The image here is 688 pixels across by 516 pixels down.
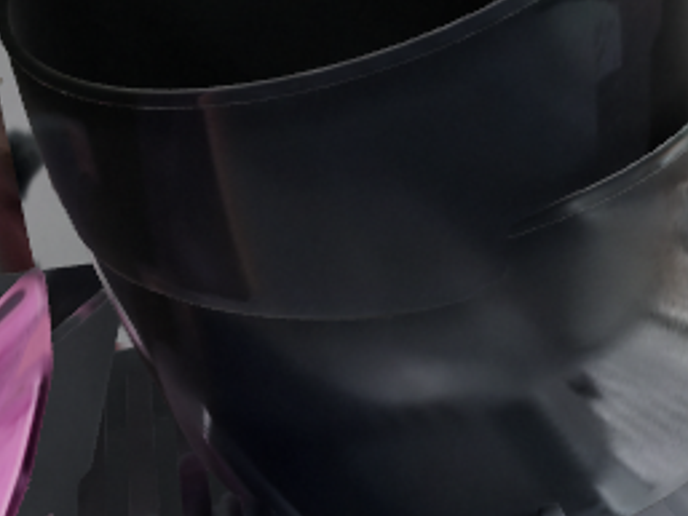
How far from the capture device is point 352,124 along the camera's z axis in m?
0.38

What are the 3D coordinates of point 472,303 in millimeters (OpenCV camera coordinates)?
(32, 11, 410)

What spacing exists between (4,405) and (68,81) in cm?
8.9

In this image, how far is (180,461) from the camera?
0.52 m

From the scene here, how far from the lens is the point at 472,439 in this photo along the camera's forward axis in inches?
16.90

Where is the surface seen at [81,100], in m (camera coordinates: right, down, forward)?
(-0.068, -0.041, 0.420)

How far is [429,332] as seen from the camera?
1.362ft

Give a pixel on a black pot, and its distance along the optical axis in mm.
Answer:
(311, 92), 381 mm

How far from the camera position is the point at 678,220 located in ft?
1.36

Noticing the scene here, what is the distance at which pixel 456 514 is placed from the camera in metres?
0.44

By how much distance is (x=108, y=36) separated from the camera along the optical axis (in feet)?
1.81

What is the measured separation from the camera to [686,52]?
1.413 ft
